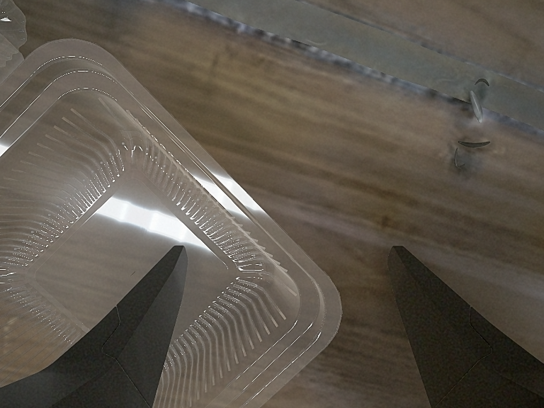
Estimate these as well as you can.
After a 90 mm push forward along its pointing axis, is the end effector still shy of the spot at (x=207, y=132)? (yes/no)
No.
aligned with the spot at (x=207, y=132) within 25 mm? (yes/no)
No.
How much lateral travel brings the tool tip in line with the spot at (x=256, y=180)? Answer in a sentence.
It comes to 14 mm left.
Straight-line distance, gripper fingertips to the spot at (x=478, y=76)? Tell me briefly.
Approximately 120 mm.
Along the gripper's pointing direction, how far is the fingertip plane from the spot at (x=256, y=180)? Tell me briefly.
About 29 mm.
